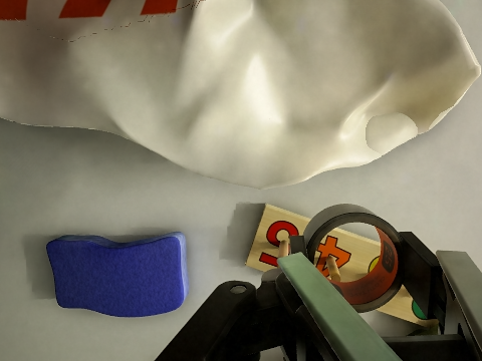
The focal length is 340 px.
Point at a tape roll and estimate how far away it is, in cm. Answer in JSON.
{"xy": [360, 299], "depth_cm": 15.6}
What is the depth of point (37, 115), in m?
0.240
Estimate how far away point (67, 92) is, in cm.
22.7
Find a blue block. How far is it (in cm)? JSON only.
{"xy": [147, 285], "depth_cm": 29.0}
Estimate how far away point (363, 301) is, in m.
0.154
